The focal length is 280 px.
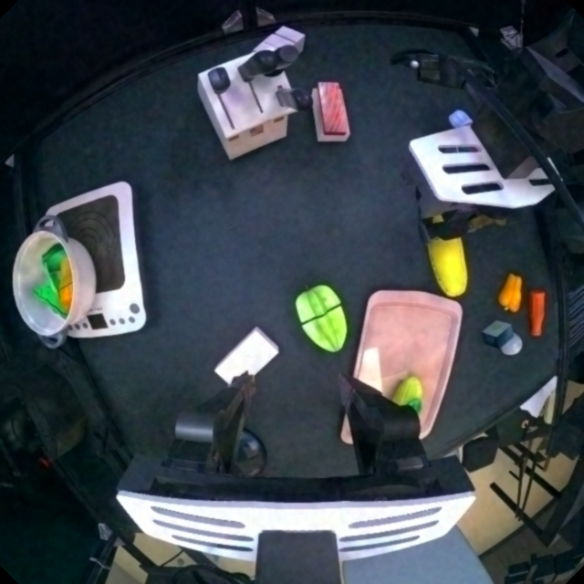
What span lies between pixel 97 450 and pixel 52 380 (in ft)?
0.423

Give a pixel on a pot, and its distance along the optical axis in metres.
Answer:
(31,260), 0.232 metres

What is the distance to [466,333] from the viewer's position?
0.349 metres

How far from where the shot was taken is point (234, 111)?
0.193 meters

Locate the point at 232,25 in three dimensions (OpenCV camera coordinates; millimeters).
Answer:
(-83, -371, 248)

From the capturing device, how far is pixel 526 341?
1.187 feet

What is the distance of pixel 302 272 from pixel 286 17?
1.290 feet

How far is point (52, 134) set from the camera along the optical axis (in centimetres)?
27.5

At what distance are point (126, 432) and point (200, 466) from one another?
0.343m

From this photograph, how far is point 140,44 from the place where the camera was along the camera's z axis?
0.231 meters

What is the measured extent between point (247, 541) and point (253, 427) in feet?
0.898

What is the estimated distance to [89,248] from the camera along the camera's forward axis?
269mm

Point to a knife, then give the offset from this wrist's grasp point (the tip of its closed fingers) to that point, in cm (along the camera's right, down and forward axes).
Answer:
(255,67), offset (-2.9, -21.7, -4.4)

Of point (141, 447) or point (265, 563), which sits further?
point (141, 447)

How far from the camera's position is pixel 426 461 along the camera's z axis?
0.096 metres

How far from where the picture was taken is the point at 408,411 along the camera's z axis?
0.116 meters

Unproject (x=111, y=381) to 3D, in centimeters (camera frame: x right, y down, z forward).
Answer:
(-25.7, 12.8, 32.0)

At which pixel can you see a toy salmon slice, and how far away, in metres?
(334,123), 0.275 metres

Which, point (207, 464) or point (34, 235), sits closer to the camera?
point (207, 464)
